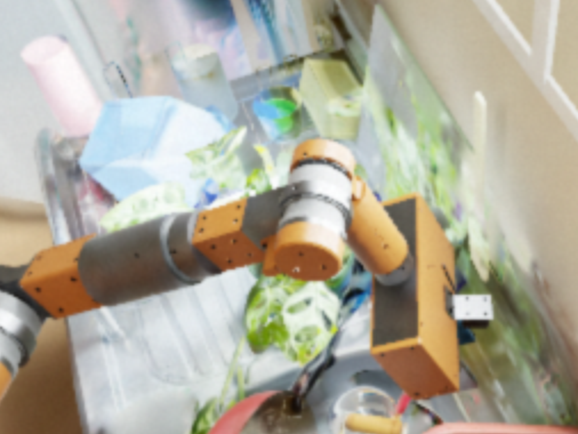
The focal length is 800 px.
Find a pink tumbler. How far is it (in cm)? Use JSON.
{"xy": [60, 60], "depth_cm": 115.0}
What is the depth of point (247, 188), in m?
0.807
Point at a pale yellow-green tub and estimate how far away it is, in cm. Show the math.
Pixel: (341, 101)
Edge pixels: (331, 50), (331, 139)
Size in pixels = 139 − 50 = 89 px
Real size ≈ 14.3 cm
Distance from the camera = focal length × real size / size in pixels = 800 × 14.3 / 89 = 128.5 cm
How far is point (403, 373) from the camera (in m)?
0.661
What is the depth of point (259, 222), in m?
0.550
